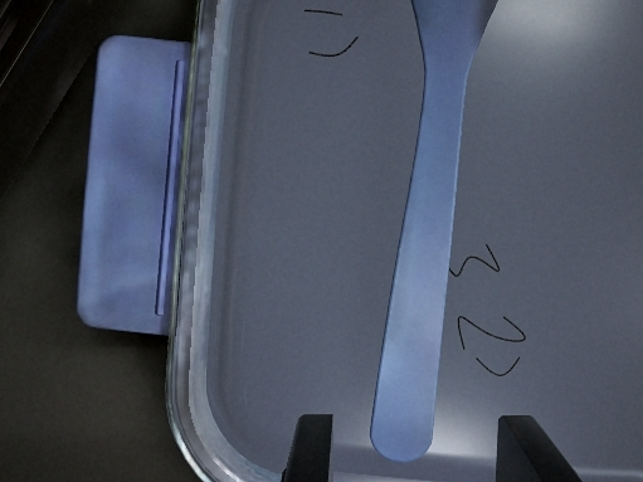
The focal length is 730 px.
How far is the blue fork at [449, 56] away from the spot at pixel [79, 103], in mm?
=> That's roughly 109 millimeters.
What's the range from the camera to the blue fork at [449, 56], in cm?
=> The camera is 19.4 centimeters from the blue fork at [449, 56].
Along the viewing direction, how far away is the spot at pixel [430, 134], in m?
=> Maybe 0.195 meters.
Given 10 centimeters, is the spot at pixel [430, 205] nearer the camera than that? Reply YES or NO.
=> NO.
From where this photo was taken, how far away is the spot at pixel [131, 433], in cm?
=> 21.8 centimeters from the camera.
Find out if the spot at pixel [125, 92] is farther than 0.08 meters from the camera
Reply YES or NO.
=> YES.
